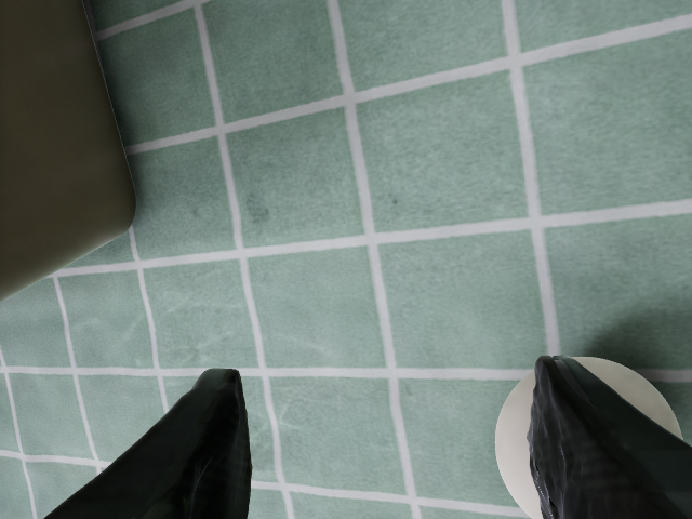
### which is deeper pixel (648, 108) or pixel (298, 509)
pixel (298, 509)

### Depth-wise, which is further back, pixel (448, 207) or pixel (34, 414)?
pixel (34, 414)

### which of pixel (257, 218) and pixel (656, 57) does the camera see from farther away
pixel (257, 218)

### Give me the direct distance from pixel (257, 218) to pixel (448, 207).
6.4 centimeters

### Find out if pixel (366, 231) is farther than 10 centimeters from the camera
yes

### Find the distance between pixel (366, 231) and pixel (656, 57).
8.6 centimeters

